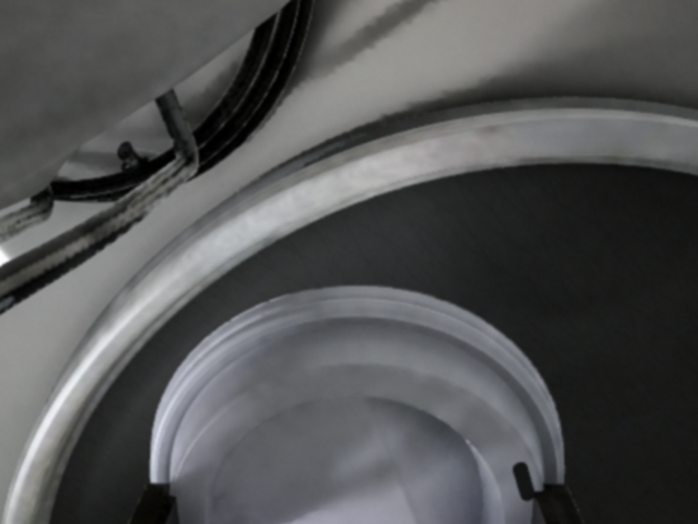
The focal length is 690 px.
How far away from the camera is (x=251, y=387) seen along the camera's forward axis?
0.407 feet

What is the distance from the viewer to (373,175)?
8.70 inches

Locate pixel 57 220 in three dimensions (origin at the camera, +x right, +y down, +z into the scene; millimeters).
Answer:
(-107, -15, 259)

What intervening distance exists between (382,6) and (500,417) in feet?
0.523

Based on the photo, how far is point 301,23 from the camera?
0.232 metres

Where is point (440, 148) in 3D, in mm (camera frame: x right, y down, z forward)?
(29, -35, 219)

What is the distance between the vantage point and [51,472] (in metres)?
0.266

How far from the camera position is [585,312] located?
0.824ft

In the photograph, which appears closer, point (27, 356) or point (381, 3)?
point (381, 3)

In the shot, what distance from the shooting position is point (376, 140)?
23.8 centimetres

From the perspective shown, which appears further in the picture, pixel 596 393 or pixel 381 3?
pixel 596 393

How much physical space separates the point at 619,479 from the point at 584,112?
0.150 meters

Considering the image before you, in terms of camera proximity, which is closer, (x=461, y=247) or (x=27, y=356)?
(x=461, y=247)

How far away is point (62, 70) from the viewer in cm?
9.4

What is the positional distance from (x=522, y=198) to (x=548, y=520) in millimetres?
135

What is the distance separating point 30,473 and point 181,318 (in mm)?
85

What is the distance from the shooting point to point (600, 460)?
272 mm
